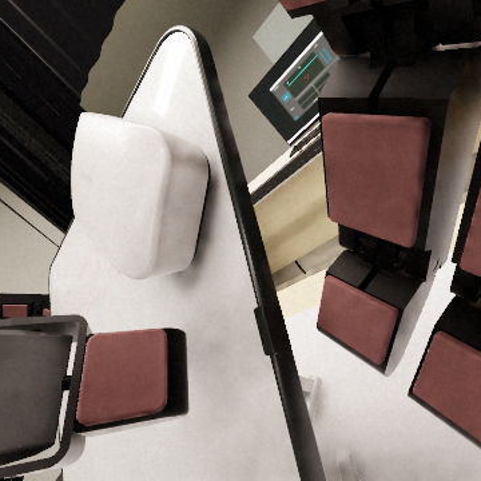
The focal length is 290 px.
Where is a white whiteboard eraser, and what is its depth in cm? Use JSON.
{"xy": [161, 205], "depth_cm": 9.6}
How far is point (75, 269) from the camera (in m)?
0.28
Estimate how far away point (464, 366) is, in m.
0.07
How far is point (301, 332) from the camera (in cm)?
32.3
